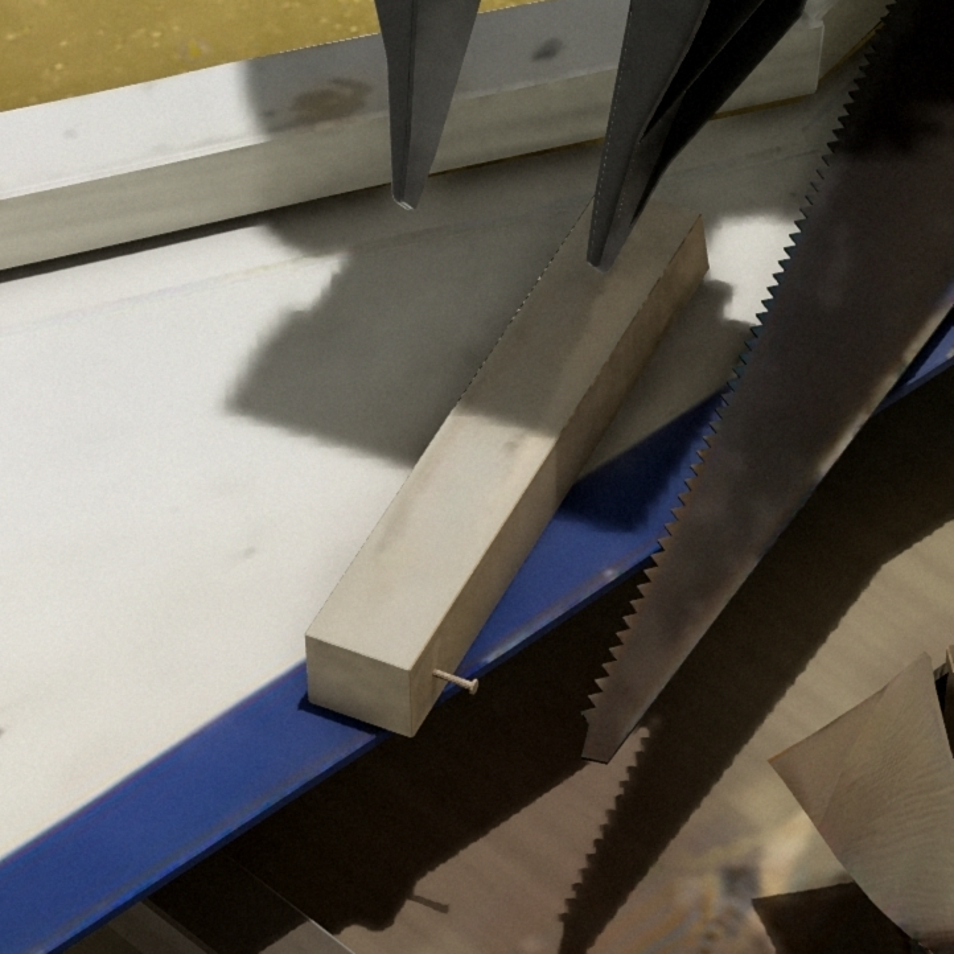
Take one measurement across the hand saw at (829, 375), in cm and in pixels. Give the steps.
Real size ≈ 3.6 cm
Endpoints: (744, 339), (883, 399)
Size in pixels = √((883 − 744)² + (399 − 339)²) = 151 px
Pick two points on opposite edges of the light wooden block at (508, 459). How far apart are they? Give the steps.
Real size ≈ 3.5 cm
Endpoints: (446, 418), (564, 496)
Size in pixels = √((564 − 446)² + (496 − 418)²) = 141 px
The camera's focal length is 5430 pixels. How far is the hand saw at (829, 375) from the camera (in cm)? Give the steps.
Distance = focal length × real size ÷ size in pixels = 5430 × 3.6 ÷ 151 = 129.5 cm
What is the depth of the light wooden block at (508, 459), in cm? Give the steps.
Distance = focal length × real size ÷ size in pixels = 5430 × 3.5 ÷ 141 = 134.8 cm
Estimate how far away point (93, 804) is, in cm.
122.2
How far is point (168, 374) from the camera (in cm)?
131.5
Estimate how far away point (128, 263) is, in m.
1.342
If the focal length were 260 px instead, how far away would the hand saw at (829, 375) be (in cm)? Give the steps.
Distance = focal length × real size ÷ size in pixels = 260 × 3.6 ÷ 151 = 6.2 cm
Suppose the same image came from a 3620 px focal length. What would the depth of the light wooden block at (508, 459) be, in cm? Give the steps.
Distance = focal length × real size ÷ size in pixels = 3620 × 3.5 ÷ 141 = 89.9 cm
